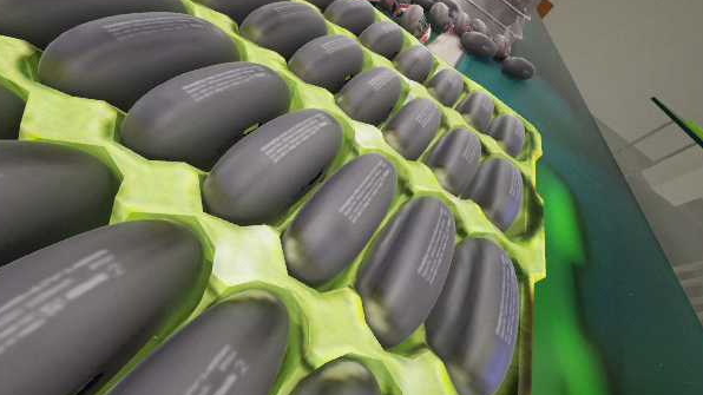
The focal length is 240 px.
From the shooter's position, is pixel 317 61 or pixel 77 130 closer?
pixel 77 130

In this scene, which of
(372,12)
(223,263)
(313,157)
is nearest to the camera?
(223,263)

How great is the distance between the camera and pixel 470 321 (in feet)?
0.249

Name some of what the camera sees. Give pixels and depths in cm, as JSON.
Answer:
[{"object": "grey oval case", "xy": [265, 166], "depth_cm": 7.6}]

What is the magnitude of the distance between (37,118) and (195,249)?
0.179 ft

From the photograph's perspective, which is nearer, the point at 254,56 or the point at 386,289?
the point at 386,289

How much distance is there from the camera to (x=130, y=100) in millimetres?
87

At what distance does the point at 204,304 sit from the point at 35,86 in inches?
3.06

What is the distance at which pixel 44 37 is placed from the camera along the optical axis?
0.085m

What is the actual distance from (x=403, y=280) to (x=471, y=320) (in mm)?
27

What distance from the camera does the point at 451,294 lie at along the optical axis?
87mm

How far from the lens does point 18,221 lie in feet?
0.174

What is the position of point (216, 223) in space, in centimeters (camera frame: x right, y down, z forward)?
(-3.7, 0.7, 7.0)

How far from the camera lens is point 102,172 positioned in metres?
0.067

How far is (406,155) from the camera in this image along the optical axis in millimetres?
121

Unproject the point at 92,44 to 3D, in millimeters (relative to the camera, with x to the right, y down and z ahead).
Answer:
(-77, -46, 77)

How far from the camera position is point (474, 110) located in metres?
0.169

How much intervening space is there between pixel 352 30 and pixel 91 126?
6.65 inches
